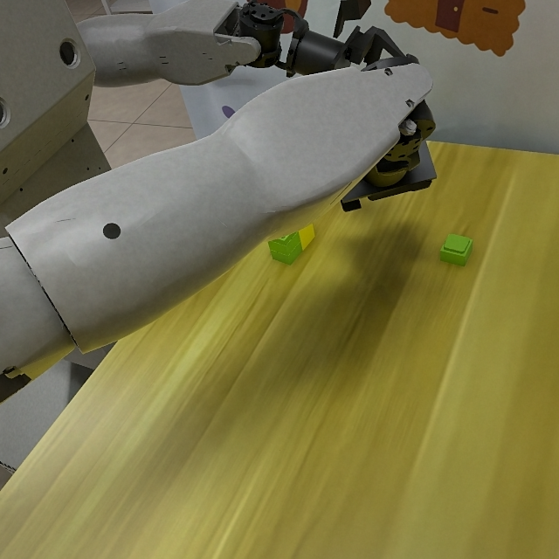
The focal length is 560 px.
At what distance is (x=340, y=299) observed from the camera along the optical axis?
714mm

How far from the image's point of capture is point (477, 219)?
76.2cm

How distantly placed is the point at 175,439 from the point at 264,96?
39.7 cm

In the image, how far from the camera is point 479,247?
2.384ft

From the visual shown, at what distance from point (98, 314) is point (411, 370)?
0.393 meters

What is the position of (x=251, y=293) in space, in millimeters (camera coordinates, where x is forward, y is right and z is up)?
(751, -38, -19)

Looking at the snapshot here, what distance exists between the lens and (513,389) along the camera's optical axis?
585 millimetres

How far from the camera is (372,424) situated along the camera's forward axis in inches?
23.19

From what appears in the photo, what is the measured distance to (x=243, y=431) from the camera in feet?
2.013

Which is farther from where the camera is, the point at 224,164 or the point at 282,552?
the point at 282,552

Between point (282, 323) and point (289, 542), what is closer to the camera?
point (289, 542)

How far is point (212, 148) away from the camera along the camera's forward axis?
38.3 cm

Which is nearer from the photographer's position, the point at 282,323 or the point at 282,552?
the point at 282,552

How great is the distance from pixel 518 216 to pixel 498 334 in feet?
0.662

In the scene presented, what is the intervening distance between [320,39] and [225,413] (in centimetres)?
49.4

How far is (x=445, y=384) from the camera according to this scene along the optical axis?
1.981 ft

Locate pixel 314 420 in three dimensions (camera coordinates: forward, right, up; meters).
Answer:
(0.606, 0.038, -0.153)

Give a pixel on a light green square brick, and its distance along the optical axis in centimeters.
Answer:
[453, 244], 70.7 centimeters
